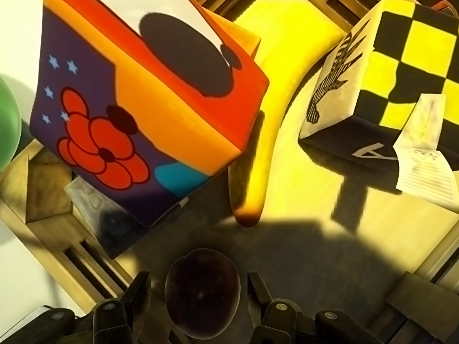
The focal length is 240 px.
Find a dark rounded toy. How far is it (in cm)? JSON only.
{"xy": [212, 297], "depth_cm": 14.4}
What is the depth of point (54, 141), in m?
0.11
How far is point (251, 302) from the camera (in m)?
0.13
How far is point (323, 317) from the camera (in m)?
0.09
